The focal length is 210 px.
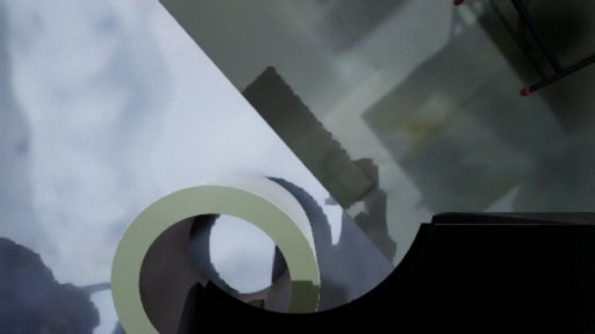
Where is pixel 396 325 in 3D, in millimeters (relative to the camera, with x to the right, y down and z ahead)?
(7, 11, 14)

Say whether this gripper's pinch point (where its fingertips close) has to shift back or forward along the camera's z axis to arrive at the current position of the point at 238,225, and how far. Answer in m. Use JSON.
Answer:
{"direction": "forward", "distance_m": 0.053}

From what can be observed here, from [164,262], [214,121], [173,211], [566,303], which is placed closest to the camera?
[566,303]

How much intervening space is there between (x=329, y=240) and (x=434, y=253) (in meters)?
0.146

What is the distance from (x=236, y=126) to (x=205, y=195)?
61mm

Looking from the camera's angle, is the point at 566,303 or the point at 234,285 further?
the point at 234,285

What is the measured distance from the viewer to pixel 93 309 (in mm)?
156

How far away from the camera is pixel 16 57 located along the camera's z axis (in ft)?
0.461

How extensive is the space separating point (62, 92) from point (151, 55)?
0.222 feet

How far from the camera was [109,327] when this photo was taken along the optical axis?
15.7 cm

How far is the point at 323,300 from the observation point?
0.510ft

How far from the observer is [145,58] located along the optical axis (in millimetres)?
141

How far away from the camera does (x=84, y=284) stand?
154 millimetres

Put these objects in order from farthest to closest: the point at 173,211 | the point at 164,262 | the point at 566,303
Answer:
the point at 164,262
the point at 173,211
the point at 566,303

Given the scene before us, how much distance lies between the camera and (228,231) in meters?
0.151

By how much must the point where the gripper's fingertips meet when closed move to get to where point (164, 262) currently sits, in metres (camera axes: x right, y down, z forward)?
(-0.083, -0.009, 0.026)

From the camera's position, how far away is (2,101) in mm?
143

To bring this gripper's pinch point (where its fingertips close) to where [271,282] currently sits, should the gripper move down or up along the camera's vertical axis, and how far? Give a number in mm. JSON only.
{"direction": "down", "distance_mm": 20}

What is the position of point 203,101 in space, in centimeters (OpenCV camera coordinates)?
(-6.5, -4.5, 14.3)

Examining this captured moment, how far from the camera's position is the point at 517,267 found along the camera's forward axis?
0.014 meters

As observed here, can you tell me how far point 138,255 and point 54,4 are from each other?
177 millimetres

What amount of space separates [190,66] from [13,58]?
0.120 m

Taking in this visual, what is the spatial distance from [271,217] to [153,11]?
15.8 cm

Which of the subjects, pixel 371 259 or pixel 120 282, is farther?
pixel 371 259

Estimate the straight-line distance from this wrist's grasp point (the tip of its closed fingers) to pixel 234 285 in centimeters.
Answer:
8.0

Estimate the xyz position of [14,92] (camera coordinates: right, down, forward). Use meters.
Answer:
(-0.194, -0.052, 0.142)
